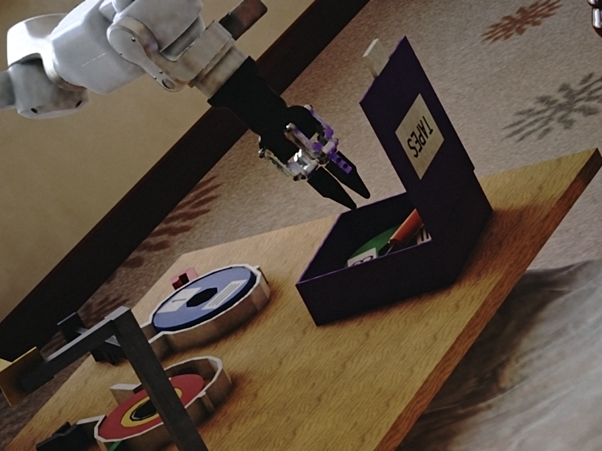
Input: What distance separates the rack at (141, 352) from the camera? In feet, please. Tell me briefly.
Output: 8.7ft or so.
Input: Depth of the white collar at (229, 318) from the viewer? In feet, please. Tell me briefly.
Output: Around 10.6ft.
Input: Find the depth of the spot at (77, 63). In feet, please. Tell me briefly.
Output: 10.7ft or so.
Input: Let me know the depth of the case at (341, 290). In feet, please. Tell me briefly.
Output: It's roughly 10.1ft from the lens.
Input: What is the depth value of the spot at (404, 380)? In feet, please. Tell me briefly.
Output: About 9.4ft.
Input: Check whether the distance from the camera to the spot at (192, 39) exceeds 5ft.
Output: Yes
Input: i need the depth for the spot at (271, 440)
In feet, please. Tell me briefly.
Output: Roughly 9.5ft from the viewpoint.
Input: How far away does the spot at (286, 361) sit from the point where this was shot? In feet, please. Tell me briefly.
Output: That's 10.1ft.
